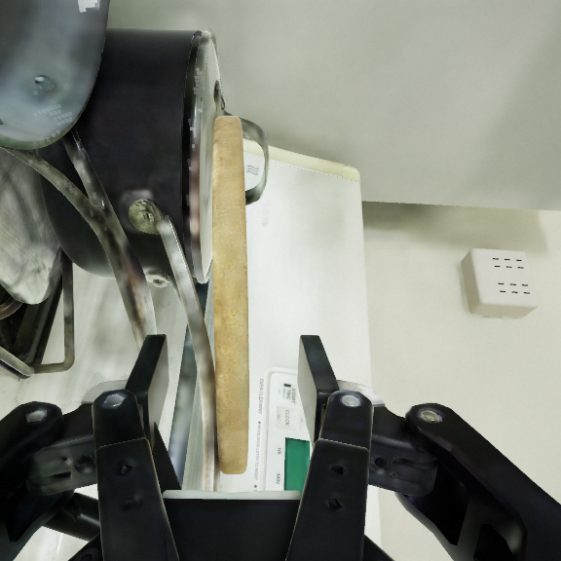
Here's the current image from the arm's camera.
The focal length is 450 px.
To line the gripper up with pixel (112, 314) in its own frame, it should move 11.6cm to the left and 9.9cm down.
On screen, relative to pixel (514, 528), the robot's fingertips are higher.
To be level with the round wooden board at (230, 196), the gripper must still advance 1.4cm.
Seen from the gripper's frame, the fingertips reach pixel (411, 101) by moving 18.8cm to the right, 9.6cm up and 35.7cm forward.
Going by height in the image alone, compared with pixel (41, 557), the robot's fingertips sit higher.
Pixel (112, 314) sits 29.3cm from the gripper's fingertips.
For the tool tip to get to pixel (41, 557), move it 14.3cm to the left, 22.7cm down and 9.5cm forward.
